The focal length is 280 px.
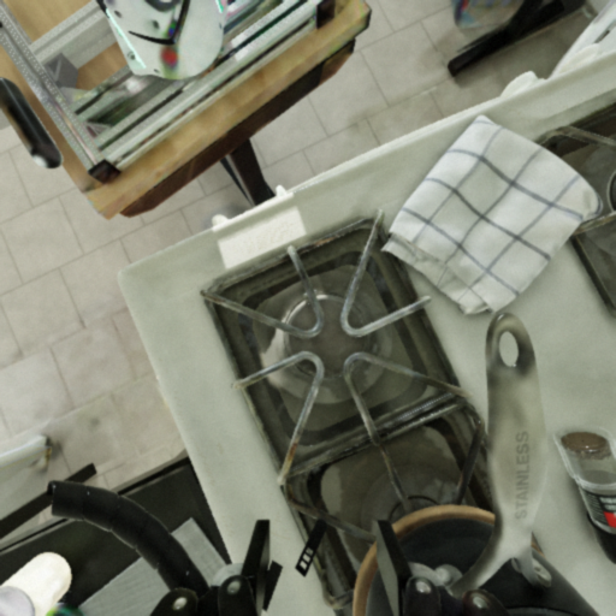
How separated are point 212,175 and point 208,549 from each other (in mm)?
1304

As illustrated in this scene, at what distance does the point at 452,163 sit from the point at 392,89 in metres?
1.301

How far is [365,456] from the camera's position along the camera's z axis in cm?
31.2

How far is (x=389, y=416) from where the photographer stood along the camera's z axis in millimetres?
299

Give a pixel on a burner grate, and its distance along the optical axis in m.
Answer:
(480,437), 0.253 m

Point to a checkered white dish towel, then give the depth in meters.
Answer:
(463, 226), 0.278 meters

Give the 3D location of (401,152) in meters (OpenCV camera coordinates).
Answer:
(0.099, -0.166, 0.294)

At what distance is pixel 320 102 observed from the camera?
4.104 ft

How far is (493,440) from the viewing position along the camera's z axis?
0.440 feet

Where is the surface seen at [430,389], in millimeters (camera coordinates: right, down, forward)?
(135, 90, 306)

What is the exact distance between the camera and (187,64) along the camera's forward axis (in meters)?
0.431

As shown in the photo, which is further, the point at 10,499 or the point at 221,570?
the point at 10,499

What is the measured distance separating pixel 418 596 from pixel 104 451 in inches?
60.29

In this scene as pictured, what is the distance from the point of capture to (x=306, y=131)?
1246 mm

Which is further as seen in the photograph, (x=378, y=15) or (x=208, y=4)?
(x=378, y=15)

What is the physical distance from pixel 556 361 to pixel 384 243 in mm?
217

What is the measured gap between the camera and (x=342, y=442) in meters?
0.299

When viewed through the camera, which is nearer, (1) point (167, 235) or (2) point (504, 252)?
(2) point (504, 252)

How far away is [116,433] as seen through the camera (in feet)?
3.954
